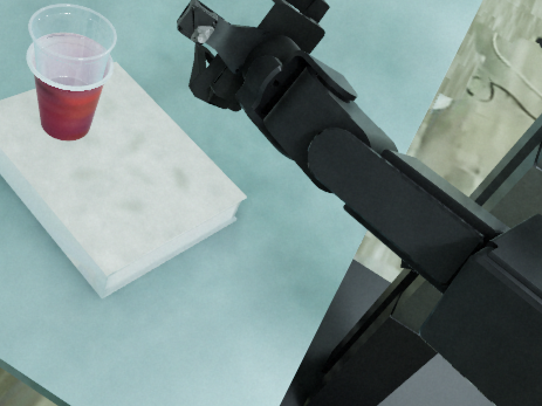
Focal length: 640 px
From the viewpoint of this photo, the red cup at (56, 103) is 564 mm away.
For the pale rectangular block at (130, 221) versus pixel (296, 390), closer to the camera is the pale rectangular block at (130, 221).
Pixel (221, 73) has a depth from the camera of 584 mm.
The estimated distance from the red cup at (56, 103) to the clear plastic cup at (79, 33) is 69 mm.
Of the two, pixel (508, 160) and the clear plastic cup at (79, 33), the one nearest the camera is the clear plastic cup at (79, 33).
